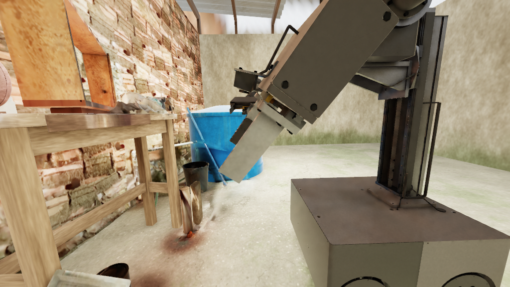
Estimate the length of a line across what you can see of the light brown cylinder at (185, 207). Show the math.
Real size ≈ 27.9 cm
Edge pixels: (184, 186), (188, 231)
Size in pixels = √((188 - 184)² + (231 - 186)²) = 45 px
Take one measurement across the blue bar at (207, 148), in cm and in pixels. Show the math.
Real size ≈ 89.5 cm
Edge pixels: (186, 107), (226, 186)
Size in pixels = √((226 - 186)² + (186 - 107)²) = 89 px
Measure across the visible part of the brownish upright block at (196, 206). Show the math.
Real size ≈ 28.3 cm
Edge pixels: (194, 181), (198, 224)
Size in pixels = √((198 - 194)² + (224 - 181)²) = 43 px
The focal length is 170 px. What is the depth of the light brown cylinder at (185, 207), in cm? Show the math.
Distance from the camera = focal length · real size / size in pixels = 170 · 27.9 / 45 = 105.4 cm
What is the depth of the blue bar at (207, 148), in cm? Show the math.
Distance from the camera = focal length · real size / size in pixels = 170 · 89.5 / 89 = 171.0 cm
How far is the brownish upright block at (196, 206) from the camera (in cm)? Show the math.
Distance from the camera = focal length · real size / size in pixels = 170 · 28.3 / 43 = 111.9 cm
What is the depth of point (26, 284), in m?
0.447
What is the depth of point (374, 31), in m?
0.109
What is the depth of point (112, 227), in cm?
113.3
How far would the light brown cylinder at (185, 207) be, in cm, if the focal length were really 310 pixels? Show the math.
Distance from the camera = focal length · real size / size in pixels = 310 · 27.9 / 45 = 192.2 cm
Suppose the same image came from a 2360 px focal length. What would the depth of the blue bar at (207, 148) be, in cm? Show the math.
Distance from the camera = focal length · real size / size in pixels = 2360 · 89.5 / 89 = 2373.3 cm
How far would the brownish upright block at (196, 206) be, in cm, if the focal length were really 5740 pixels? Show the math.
Distance from the camera = focal length · real size / size in pixels = 5740 · 28.3 / 43 = 3777.7 cm
